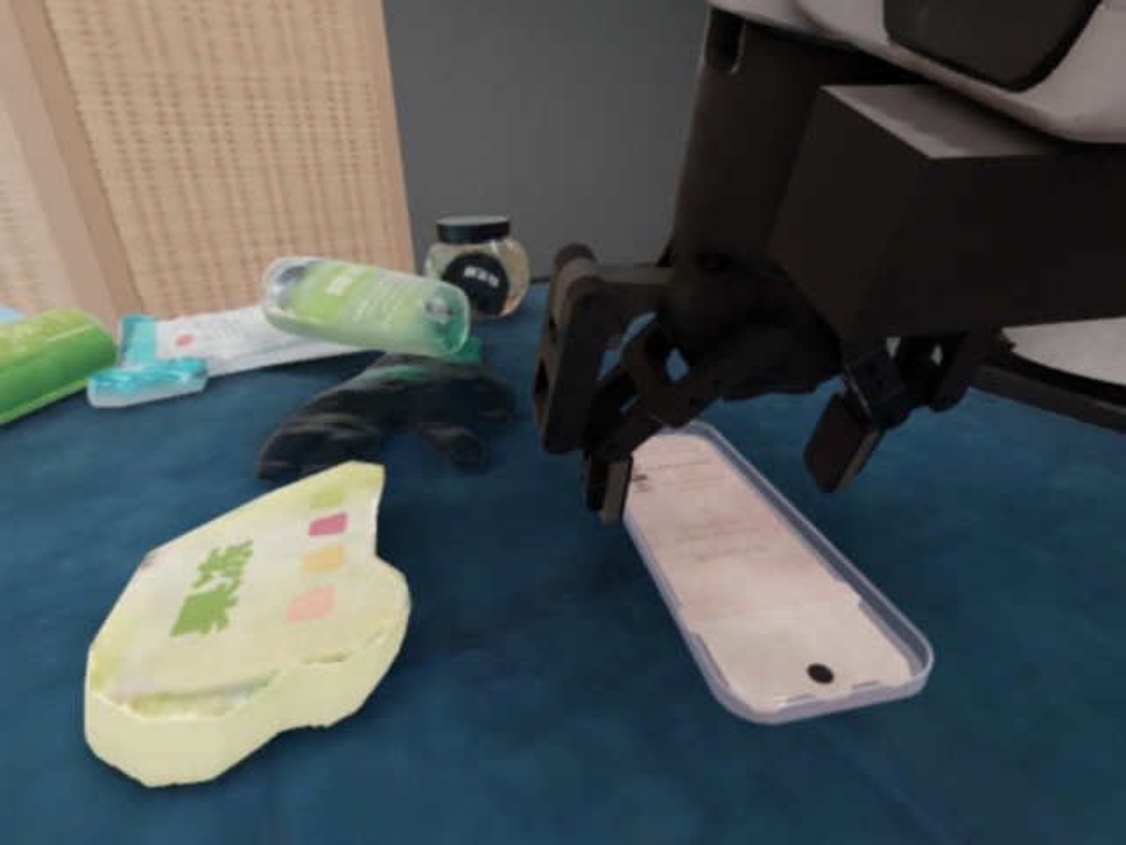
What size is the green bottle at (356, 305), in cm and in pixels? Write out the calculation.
Physical size ≈ 13.9 cm
Endpoints: (260, 289), (469, 324)
Apparent size = sqrt((469 - 260)^2 + (324 - 289)^2) = 212 px
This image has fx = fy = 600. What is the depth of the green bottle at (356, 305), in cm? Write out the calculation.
Depth = focal length * physical size / apparent size = 600 * 13.9 / 212 = 39.3 cm
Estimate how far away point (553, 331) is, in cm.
17.3
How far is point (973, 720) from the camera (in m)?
0.17
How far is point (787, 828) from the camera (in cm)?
14.2
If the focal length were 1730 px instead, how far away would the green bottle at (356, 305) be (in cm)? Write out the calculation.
Depth = focal length * physical size / apparent size = 1730 * 13.9 / 212 = 113.4 cm
